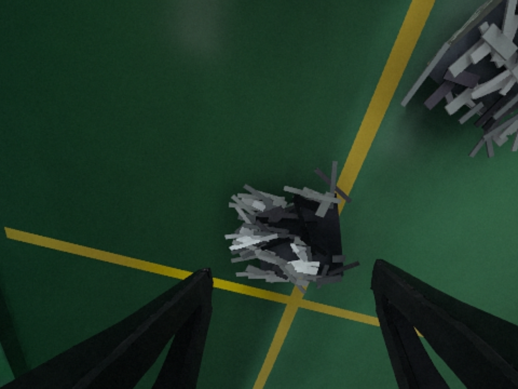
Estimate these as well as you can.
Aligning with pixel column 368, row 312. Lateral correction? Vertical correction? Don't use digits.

right by six centimetres, down by eight centimetres

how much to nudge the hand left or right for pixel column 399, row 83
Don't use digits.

right by five centimetres

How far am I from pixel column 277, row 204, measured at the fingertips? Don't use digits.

three centimetres

